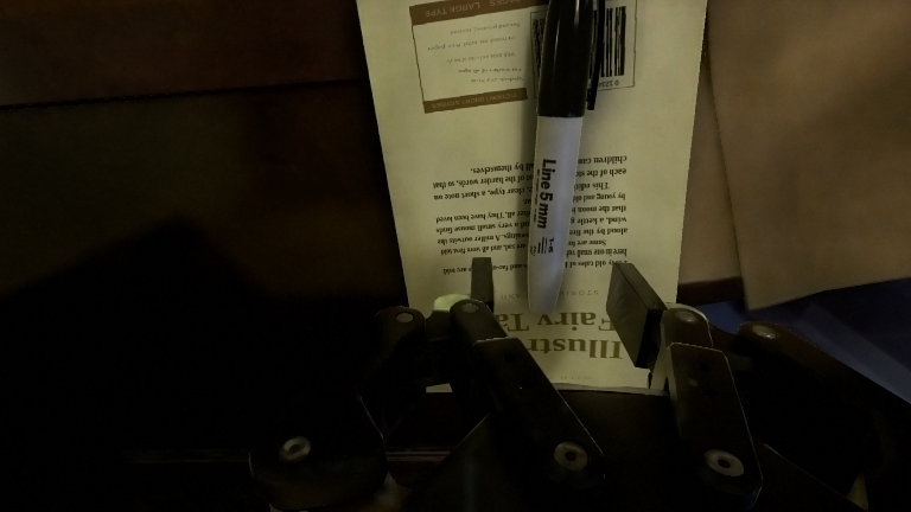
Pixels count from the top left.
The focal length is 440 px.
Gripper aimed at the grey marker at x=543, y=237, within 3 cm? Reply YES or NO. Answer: YES.
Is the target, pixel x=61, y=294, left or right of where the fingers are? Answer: Left.
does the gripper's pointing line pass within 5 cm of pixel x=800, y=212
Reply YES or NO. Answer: NO.
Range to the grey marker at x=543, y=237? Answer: 18.4 cm.
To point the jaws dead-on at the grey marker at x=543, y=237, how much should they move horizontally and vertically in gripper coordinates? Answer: 0.1 cm left and 1.2 cm up.
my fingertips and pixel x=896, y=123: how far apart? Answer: 16.4 cm.
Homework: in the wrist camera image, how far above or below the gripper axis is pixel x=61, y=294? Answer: 4.4 cm down.
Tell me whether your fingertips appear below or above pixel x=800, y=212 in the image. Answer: Below.
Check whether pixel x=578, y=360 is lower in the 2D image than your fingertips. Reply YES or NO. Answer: YES.
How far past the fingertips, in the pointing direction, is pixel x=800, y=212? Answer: 5.0 cm.
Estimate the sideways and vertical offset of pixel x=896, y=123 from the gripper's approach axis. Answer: 14.8 cm right and 5.5 cm up.
